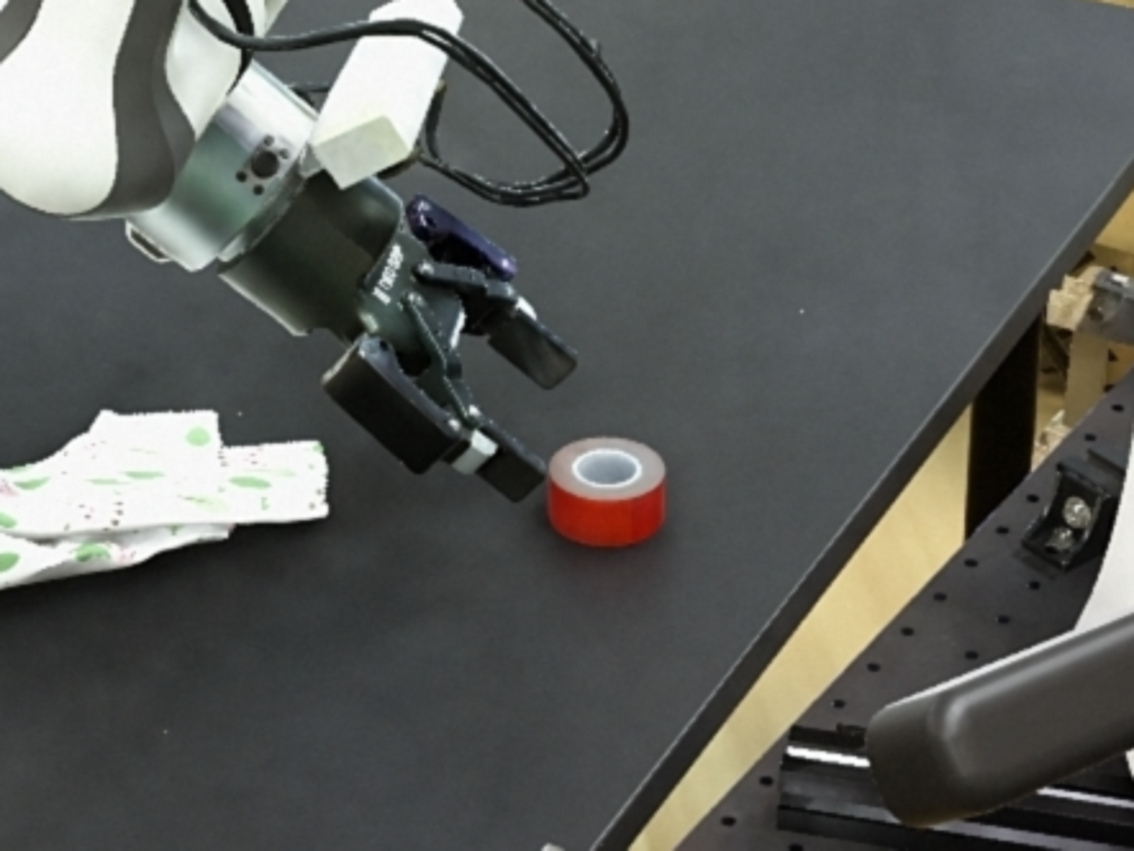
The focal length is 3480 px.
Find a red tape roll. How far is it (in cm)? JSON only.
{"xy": [591, 480], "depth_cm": 155.3}
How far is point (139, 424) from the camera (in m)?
1.615
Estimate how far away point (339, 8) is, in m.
2.008
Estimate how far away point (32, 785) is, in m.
1.383
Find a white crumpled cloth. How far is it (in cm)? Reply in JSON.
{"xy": [44, 511], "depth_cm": 148.0}
